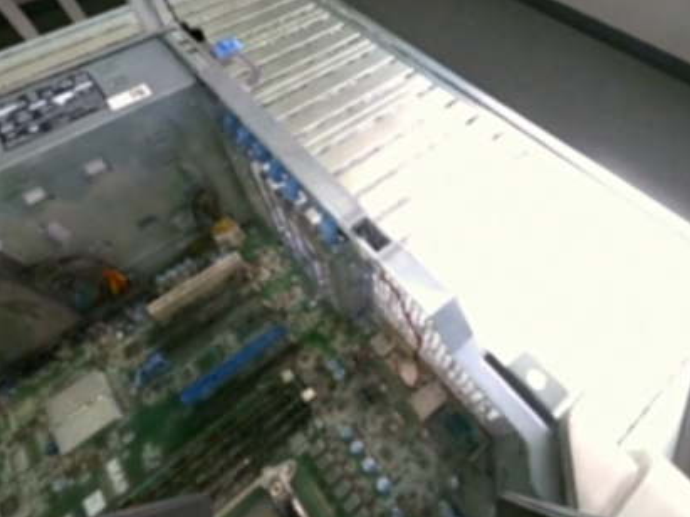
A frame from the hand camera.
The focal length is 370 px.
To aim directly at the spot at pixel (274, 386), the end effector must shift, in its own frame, down.
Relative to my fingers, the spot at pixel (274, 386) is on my left.
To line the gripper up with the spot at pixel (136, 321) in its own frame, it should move 19 cm left and 6 cm down.
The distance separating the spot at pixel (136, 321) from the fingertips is 30 cm.
